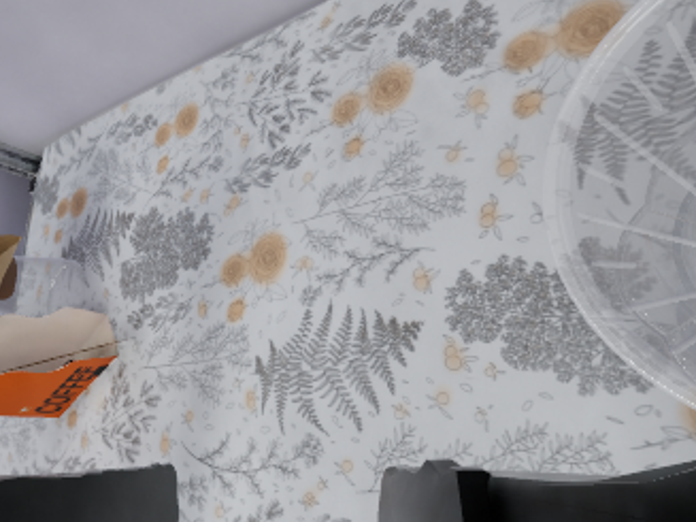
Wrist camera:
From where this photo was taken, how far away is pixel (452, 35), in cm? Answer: 41.2 cm.
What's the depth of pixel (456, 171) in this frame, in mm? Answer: 383 mm.
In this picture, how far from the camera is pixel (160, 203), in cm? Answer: 58.2 cm.
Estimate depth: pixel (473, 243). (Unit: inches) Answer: 14.3 in.
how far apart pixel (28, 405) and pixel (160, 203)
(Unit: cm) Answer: 25.9 cm.
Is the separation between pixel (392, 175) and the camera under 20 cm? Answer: No.
